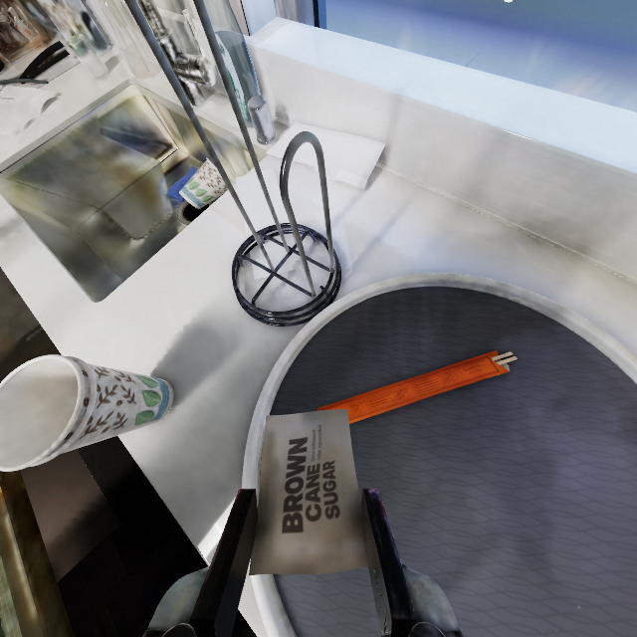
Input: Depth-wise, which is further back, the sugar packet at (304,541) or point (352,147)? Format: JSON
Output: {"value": "point (352,147)"}
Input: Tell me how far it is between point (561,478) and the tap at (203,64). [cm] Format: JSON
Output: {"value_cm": 83.0}
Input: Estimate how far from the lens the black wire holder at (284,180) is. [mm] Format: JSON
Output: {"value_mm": 124}
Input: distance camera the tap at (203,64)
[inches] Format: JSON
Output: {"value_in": 16.5}
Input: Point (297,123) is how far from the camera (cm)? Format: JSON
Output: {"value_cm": 43.2}
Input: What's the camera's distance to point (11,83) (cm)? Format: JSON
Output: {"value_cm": 64.4}
